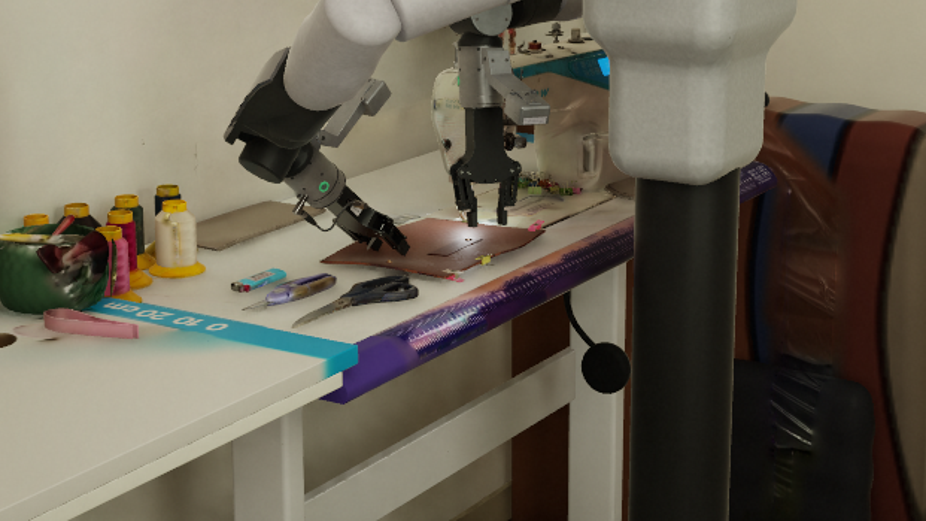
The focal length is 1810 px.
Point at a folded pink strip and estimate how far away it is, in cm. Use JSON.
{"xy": [78, 324], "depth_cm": 195.7}
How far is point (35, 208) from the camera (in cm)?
223.4
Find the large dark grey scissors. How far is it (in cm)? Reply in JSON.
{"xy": [379, 285], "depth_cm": 221.5}
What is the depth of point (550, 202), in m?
2.664
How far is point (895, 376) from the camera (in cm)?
303.1
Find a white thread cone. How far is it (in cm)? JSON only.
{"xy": [173, 241], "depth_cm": 225.3}
